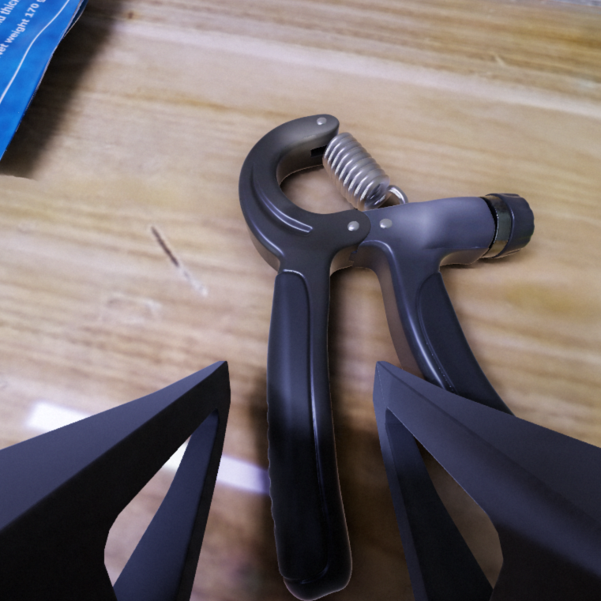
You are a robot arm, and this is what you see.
Depth to the black grip strengthener near 297,413, please. Answer in cm. No need to be exact. Write numbers in words.
Answer:
Nine centimetres.
Estimate the camera's range to pixel 318,199. Answer in cm. No need to be exact. Write numbers in words.
Answer:
Fourteen centimetres.
How far is pixel 219,415 from where the picture was taken (cm)? No need to be exact. Write numbers in words.
Answer:
Nine centimetres.
dist pixel 219,415 to the black grip strengthener near 297,413 (cm)? No need to be exact. Write numbers in words.
Answer:
Two centimetres.
Given 30 centimetres, is pixel 489,162 nearer the camera than that? (Y/N)
Answer:
Y.
Estimate how far from the lens pixel 111,254 is. Answer in cm. No need to be exact. Write numbers in words.
Answer:
Thirteen centimetres.
What's the distance from my viewpoint to pixel 462,245 (cm)? No need to be exact. Write numbers in words.
Answer:
Eleven centimetres.
